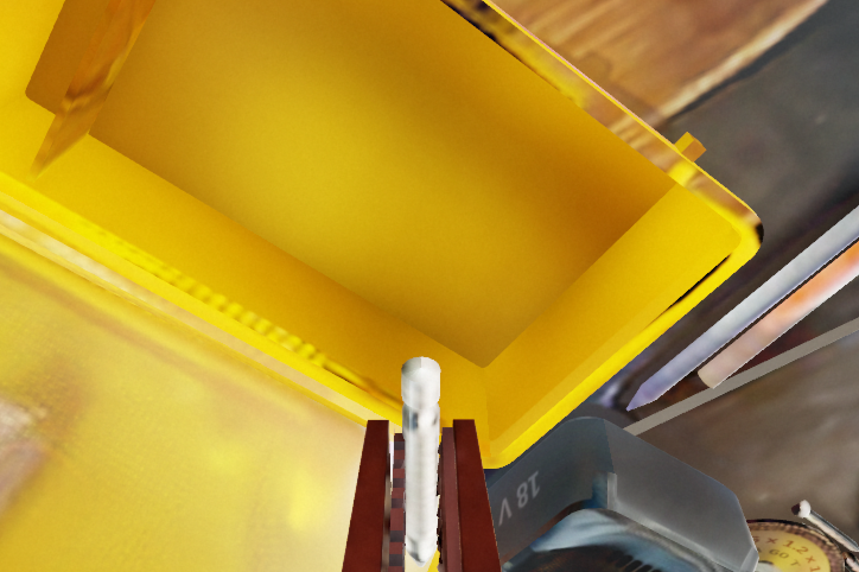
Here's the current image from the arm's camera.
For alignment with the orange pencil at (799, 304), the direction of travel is right.
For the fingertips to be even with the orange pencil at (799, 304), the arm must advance 3.3 inches.
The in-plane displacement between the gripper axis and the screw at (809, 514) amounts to 5.8 inches right and 4.7 inches down.
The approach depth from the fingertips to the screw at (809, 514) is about 3.3 inches.
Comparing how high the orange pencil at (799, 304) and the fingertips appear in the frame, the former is higher.
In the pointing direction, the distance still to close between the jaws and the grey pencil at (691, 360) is 3.3 inches.
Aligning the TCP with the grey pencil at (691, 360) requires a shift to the right.
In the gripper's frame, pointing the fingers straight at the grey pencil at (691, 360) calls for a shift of 3.5 inches right and 1.8 inches down.
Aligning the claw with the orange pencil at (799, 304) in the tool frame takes 4.6 inches right and 0.9 inches down.
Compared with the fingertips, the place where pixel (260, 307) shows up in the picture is higher.
